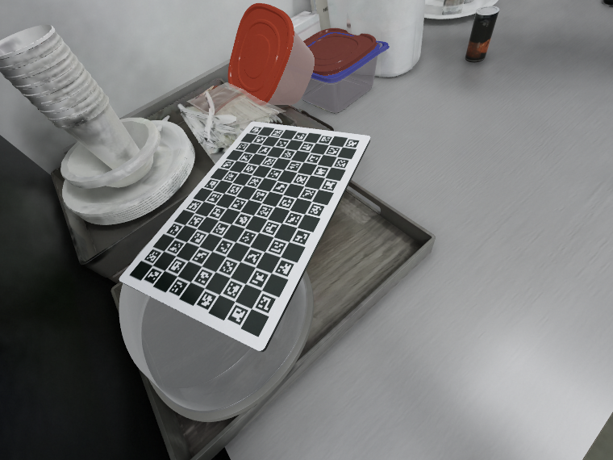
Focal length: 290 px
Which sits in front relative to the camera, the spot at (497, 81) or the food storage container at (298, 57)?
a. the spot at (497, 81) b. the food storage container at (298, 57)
b
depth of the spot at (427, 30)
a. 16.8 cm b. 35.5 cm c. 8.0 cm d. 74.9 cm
d
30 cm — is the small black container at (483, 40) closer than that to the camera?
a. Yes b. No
b
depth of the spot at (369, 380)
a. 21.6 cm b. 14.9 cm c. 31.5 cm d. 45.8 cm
c
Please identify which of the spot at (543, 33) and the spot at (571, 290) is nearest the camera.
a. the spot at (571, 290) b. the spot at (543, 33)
a
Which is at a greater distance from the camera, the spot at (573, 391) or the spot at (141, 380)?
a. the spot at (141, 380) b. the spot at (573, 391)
a
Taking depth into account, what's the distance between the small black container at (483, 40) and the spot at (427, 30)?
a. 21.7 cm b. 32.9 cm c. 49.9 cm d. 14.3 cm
a
